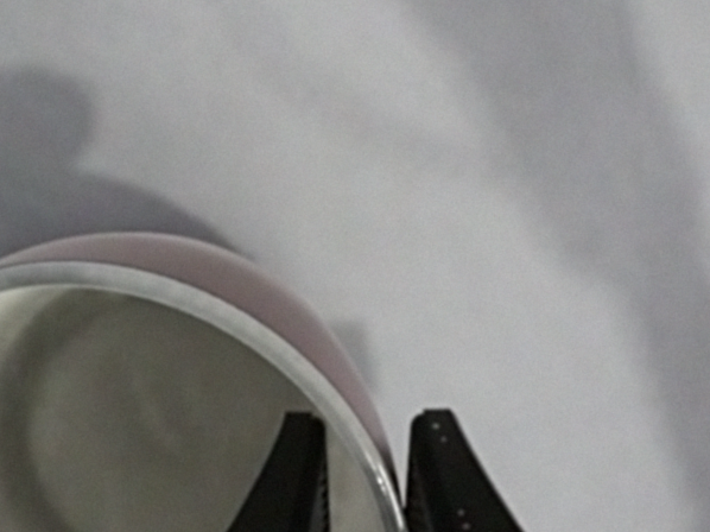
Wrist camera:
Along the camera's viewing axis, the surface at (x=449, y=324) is 18.1 centimetres out.
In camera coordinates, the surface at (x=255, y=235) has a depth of 17.2 centimetres.
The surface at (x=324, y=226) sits 17.6 centimetres from the camera.
